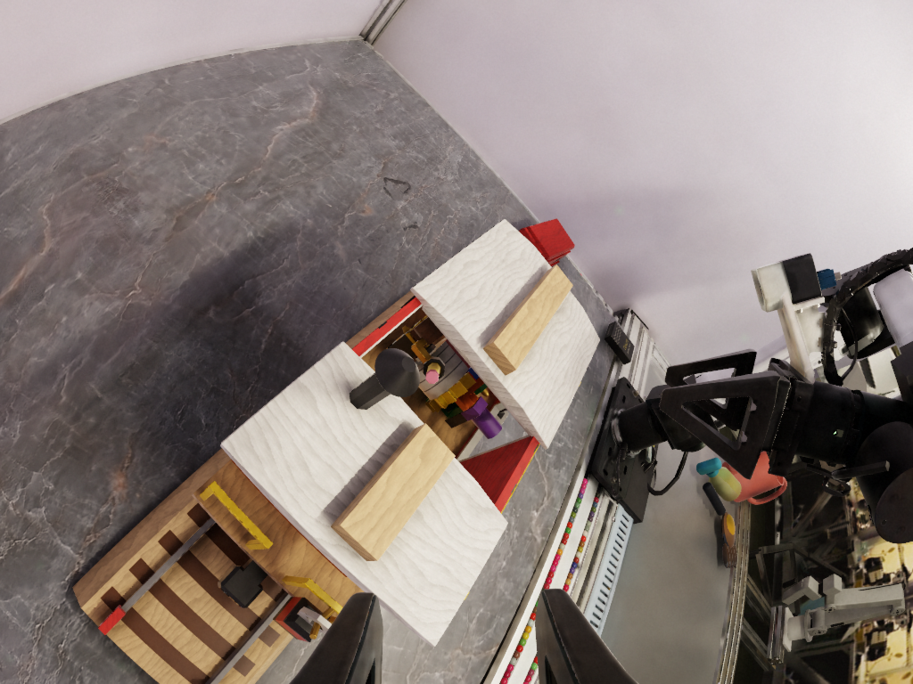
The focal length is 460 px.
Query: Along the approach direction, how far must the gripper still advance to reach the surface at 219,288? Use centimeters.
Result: 28.9
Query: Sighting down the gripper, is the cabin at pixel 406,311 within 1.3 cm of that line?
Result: no
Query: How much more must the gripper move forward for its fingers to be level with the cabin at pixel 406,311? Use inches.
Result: 6.6
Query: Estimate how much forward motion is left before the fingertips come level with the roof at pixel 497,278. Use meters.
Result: 0.220
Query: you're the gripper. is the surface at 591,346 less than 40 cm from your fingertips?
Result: yes
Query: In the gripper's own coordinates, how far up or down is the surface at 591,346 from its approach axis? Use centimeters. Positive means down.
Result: 3.3
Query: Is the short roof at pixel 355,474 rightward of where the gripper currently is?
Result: no
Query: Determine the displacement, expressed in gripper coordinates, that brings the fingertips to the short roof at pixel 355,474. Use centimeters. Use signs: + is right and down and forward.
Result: [-3.9, 2.3, 8.2]
